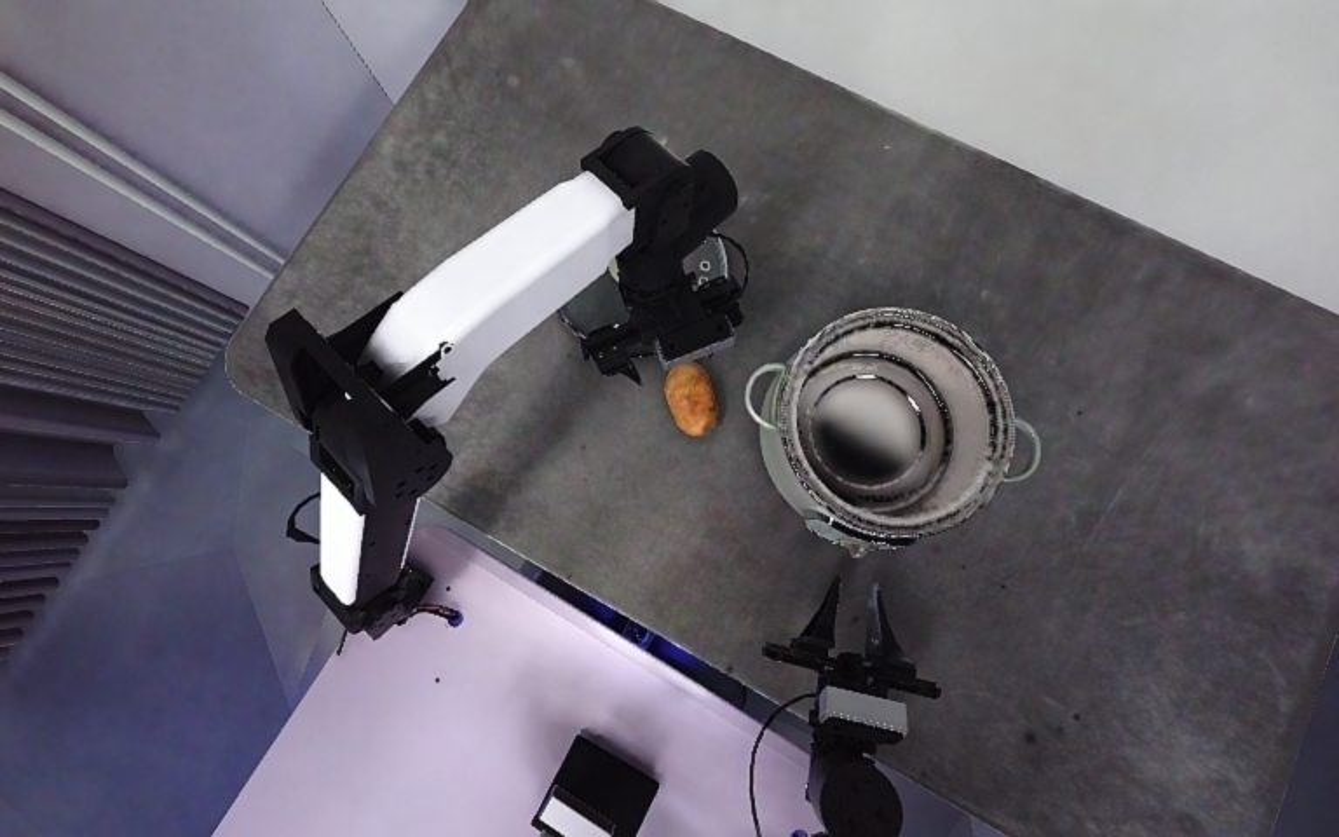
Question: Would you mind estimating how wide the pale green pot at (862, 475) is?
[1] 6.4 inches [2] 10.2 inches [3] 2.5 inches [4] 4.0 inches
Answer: 2

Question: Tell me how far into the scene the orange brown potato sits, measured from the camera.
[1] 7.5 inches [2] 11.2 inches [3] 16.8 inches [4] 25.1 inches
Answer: 4

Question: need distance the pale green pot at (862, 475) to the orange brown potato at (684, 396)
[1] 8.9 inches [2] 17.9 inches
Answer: 1

